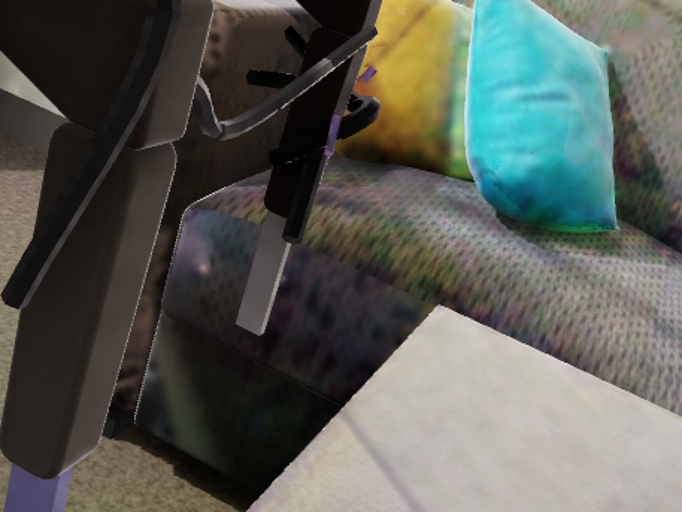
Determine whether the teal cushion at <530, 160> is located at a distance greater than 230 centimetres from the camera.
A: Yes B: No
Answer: B: No
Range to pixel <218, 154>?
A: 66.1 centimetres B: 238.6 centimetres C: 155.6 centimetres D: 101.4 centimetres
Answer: D: 101.4 centimetres
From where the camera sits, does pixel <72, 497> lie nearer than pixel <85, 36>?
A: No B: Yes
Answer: A: No
